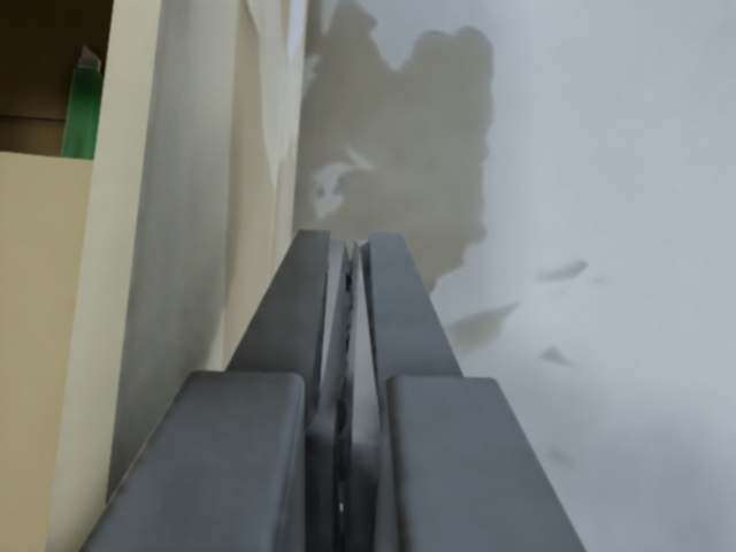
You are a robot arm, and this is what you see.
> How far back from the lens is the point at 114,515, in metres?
Looks like 0.023 m.
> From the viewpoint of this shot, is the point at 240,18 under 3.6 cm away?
no
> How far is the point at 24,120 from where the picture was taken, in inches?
Estimated at 11.7 in.
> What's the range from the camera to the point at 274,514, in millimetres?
Close to 23 mm.
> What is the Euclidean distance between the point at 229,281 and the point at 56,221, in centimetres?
About 10.1 cm apart.
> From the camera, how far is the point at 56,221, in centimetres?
Close to 14.9 cm.
